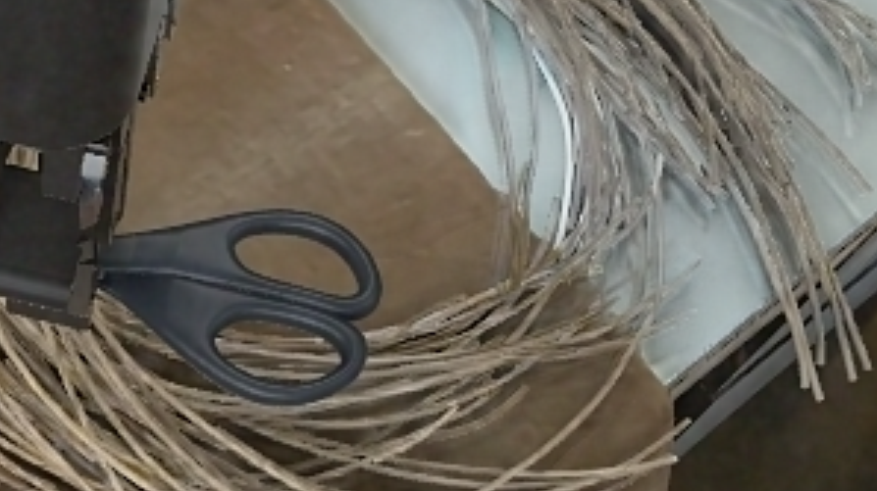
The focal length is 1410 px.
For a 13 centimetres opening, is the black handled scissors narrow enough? Yes
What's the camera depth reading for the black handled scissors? Approx. 39.0 centimetres
